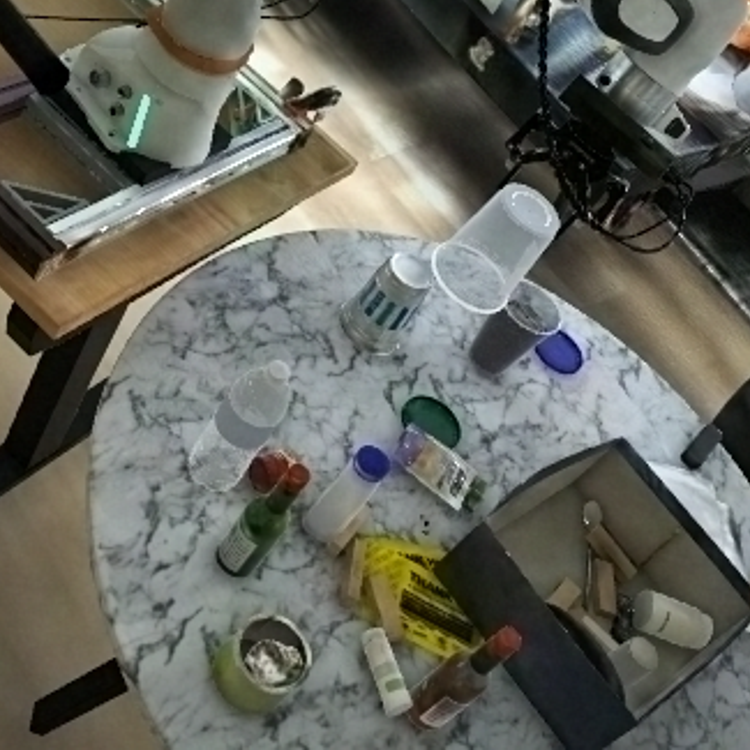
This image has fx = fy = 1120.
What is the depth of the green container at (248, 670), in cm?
108.7
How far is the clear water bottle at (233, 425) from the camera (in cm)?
119.7
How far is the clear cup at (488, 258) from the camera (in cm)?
138.4
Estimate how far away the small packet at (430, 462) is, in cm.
145.1
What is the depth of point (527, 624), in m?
1.252
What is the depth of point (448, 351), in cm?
160.6
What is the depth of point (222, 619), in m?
1.175
